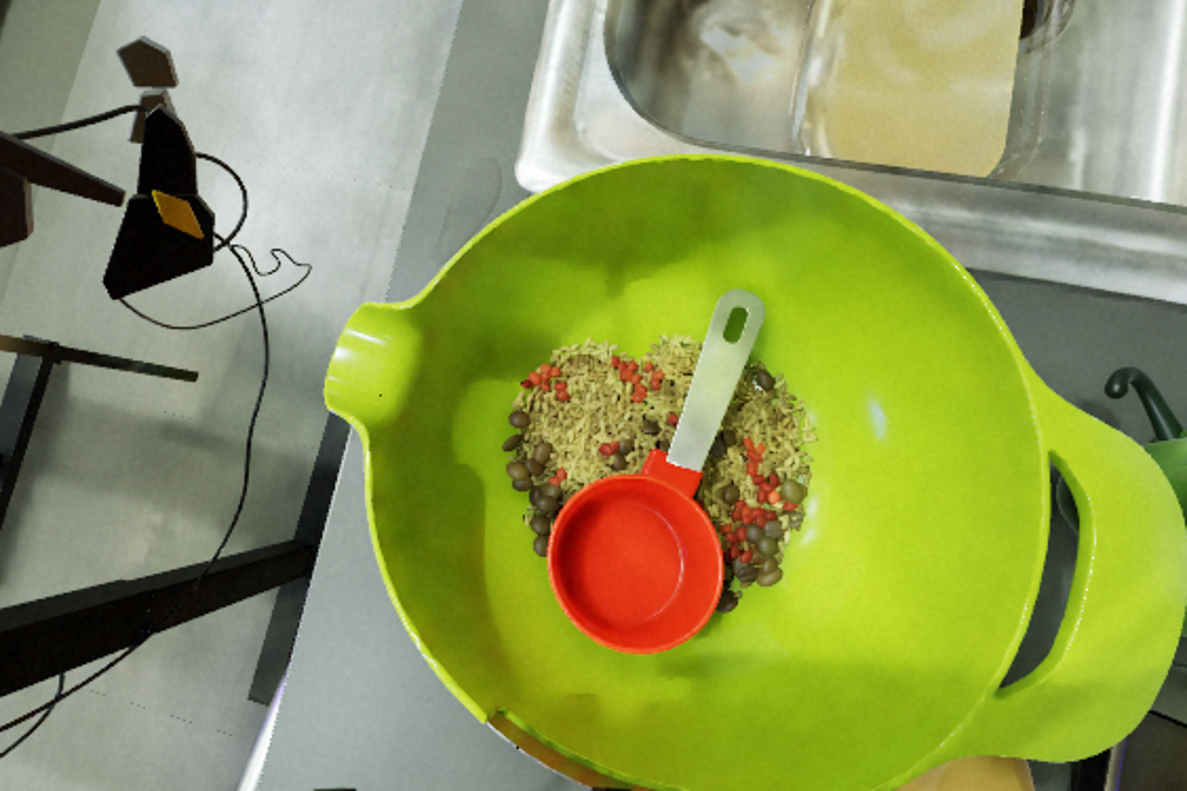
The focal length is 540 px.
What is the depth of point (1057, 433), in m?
0.142
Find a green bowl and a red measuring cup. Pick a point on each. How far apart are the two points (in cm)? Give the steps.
Green bowl: pixel (947, 515), depth ≈ 17.3 cm
Red measuring cup: pixel (646, 587), depth ≈ 21.3 cm
Gap in the image plane ≈ 9.5 cm
Depth gap = 21.3 - 17.3 = 4.0 cm
Straight-line distance = √(gap in the image plane² + depth gap²) = √(9.5² + 4.0²) = 10.3 cm
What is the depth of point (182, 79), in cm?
128.3
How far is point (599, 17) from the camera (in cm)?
26.3
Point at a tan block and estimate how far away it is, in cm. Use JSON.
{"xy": [888, 45], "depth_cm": 34.6}
